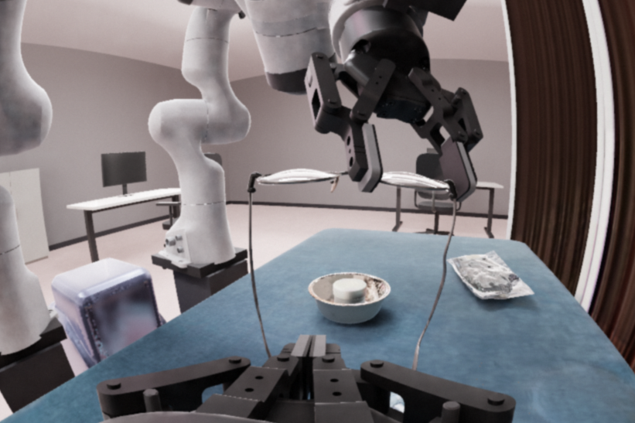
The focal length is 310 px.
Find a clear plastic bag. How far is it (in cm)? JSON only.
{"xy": [486, 274], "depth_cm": 56.7}
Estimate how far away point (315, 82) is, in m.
0.19
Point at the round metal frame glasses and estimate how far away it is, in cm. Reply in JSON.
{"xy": [306, 178], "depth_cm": 17.2}
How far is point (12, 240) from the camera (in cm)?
27.2
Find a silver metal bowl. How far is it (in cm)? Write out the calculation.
Position in the image: (326, 303)
Endpoints: (314, 298), (385, 298)
Size in the image = 385 - 314 = 71 px
Physical size ~ 10.5 cm
Depth = focal length * physical size / size in the image = 310 * 10.5 / 71 = 45.8 cm
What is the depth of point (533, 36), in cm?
82.6
